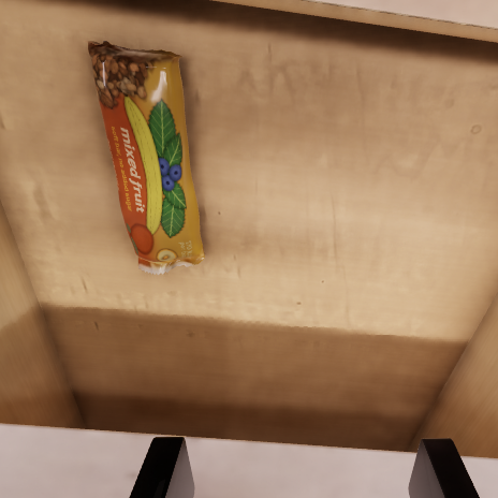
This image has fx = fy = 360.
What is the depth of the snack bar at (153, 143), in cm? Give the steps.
Physical size ~ 11.5 cm
Opposite edges: (133, 49), (180, 266)
Size in pixels = sqrt((180 - 133)**2 + (266 - 49)**2) = 222 px
Distance from the camera = focal length * physical size / size in pixels = 360 * 11.5 / 222 = 18.6 cm
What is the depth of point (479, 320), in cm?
27.9
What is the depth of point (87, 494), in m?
0.148
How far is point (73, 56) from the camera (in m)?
0.179
